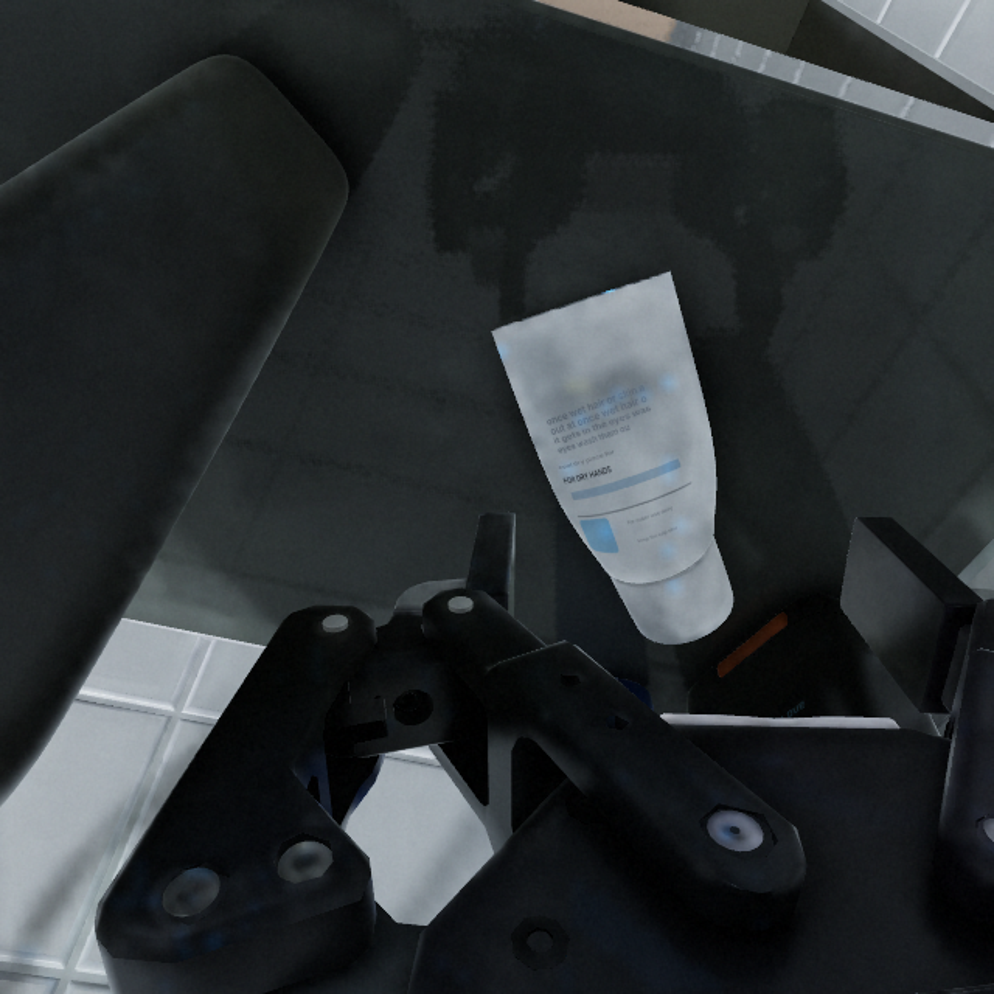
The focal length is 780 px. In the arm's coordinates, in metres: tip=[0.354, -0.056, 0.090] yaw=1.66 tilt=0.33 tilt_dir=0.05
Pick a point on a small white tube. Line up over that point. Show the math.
Small white tube: pixel (601, 466)
Where the gripper would land: (659, 479)
Offset right in the image ~ -0.014 m
Offset up in the image ~ 0.001 m
Image right, in the arm's axes = (cos(yaw), sin(yaw)) = (cos(1.66), sin(1.66)) = (-0.089, 0.996)
Image up, in the arm's axes = (-sin(yaw), cos(yaw)) = (-0.996, -0.089)
Move = offset right * image right + offset up * image up = -0.014 * (-0.089, 0.996) + 0.001 * (-0.996, -0.089) = (0.000, -0.014) m
Target = tip + move = (0.354, -0.056) + (0.000, -0.014) = (0.354, -0.070) m
Distance to move = sqrt(0.000**2 + (-0.014)**2) = 0.014 m
Already lined up (within 0.02 m)? 0.014 < 0.02, so yes
